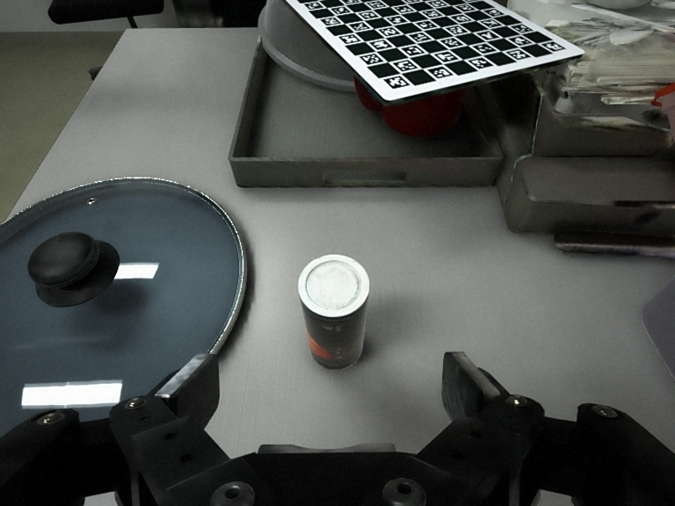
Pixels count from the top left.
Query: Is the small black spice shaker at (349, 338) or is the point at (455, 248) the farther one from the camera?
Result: The point at (455, 248).
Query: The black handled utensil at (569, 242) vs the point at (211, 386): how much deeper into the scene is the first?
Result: 19.3 centimeters.
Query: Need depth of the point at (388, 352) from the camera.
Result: 28.6 centimeters.
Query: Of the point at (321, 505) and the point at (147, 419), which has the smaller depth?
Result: The point at (321, 505).
